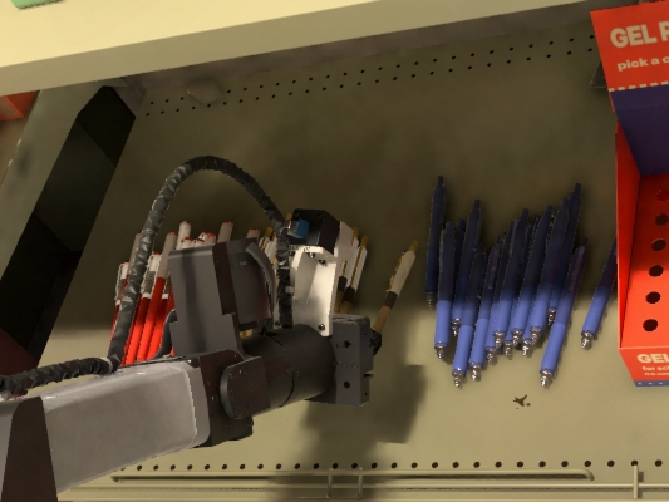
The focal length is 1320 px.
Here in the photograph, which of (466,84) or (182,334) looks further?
(466,84)

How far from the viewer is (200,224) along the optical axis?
1307 mm

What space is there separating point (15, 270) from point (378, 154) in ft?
1.700

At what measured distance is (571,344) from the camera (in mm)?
1036

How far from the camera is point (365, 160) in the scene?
49.68 inches

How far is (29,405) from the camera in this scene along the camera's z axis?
649mm

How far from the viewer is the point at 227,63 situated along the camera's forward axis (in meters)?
1.412

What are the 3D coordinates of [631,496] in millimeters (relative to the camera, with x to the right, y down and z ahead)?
(212, 175, 937)

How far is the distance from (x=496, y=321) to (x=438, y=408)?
0.084m

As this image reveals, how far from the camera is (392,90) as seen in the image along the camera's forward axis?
130.6 cm

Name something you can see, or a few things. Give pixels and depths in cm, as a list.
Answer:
- blue pen [524, 314]: 105.4 cm
- gold tipped pen [407, 255]: 112.9 cm

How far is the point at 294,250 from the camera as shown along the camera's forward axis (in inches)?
39.22

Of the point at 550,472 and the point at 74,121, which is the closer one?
the point at 550,472

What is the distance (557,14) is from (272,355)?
0.505 metres

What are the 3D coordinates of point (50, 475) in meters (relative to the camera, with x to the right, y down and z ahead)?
(-0.141, 0.111, 0.657)

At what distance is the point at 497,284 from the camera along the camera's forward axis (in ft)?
3.578

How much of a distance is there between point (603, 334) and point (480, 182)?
213 mm

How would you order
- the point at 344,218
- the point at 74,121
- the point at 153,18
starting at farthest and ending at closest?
the point at 74,121 > the point at 344,218 > the point at 153,18
